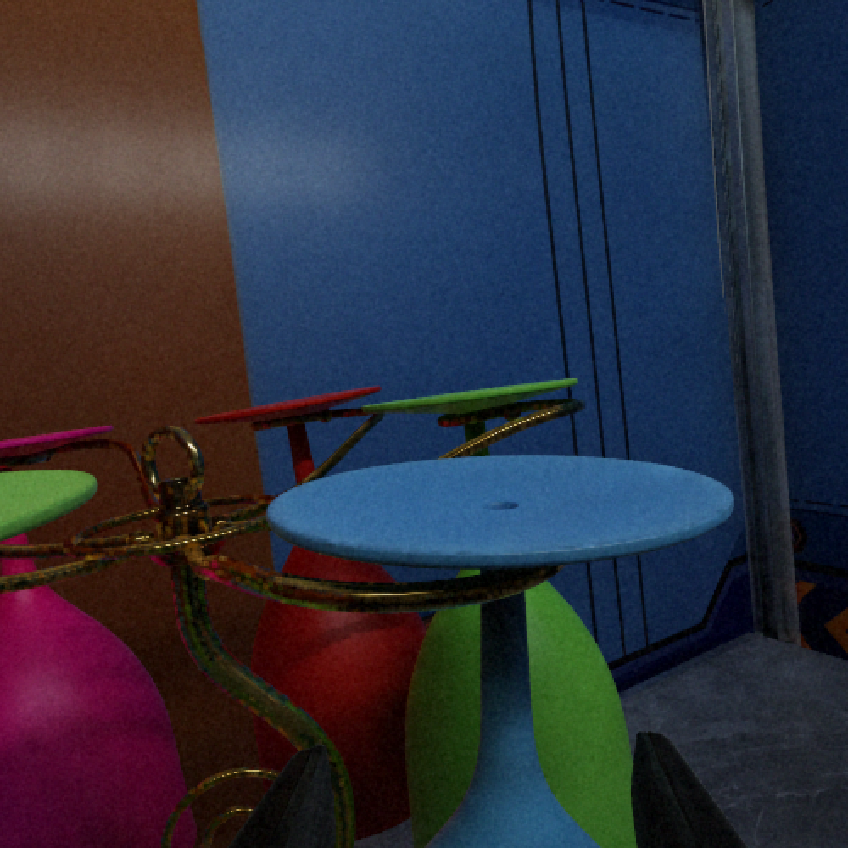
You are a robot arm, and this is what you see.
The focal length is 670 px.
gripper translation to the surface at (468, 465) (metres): left 0.002, up 0.013, forward 0.061
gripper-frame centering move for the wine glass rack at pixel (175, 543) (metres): left 0.073, down 0.013
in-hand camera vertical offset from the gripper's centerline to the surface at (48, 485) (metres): up 0.029
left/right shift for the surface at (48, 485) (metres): left 0.068
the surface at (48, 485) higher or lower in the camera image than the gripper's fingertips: higher
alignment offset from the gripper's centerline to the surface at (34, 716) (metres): left 0.148, down 0.102
